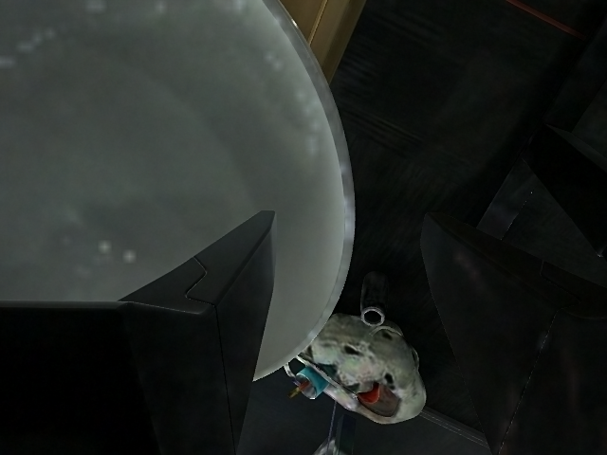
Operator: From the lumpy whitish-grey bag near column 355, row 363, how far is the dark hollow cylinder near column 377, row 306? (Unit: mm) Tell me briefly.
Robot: Just about 224 mm.
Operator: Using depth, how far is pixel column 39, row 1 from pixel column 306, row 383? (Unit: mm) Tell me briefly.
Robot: Around 1199 mm, point to point.
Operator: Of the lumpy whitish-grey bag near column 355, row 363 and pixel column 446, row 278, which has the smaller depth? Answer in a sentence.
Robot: Pixel column 446, row 278 is in front.
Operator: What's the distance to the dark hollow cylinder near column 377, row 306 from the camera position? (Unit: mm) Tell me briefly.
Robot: Maybe 1041 mm.
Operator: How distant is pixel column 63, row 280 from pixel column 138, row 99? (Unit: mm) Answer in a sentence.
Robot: The distance is about 90 mm.
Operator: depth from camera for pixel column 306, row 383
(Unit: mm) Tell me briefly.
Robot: Roughly 1203 mm from the viewpoint.
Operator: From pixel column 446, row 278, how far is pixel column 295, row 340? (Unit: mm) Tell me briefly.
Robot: ~61 mm
